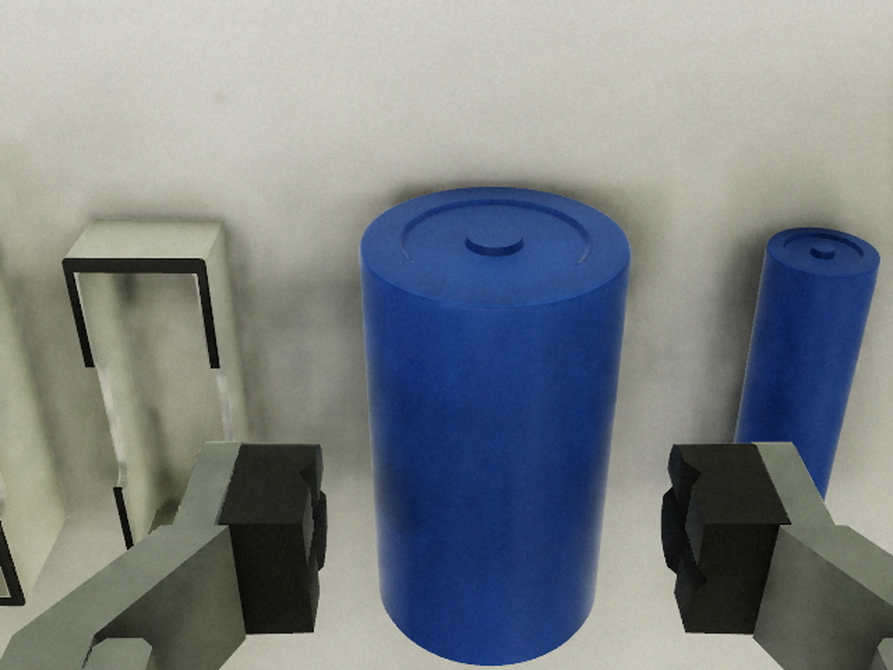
How far must the end effector move forward until its tips are level with the point at <207, 134>? No need to be exact.
Approximately 2 cm
How far left or right of the fingertips is the thin blue cylinder at <823, 299>? No need to be exact.
Right by 4 cm
How far ahead of the fingertips, in the direction they point, is the thin blue cylinder at <823, 299>? No need to be exact.
Approximately 1 cm
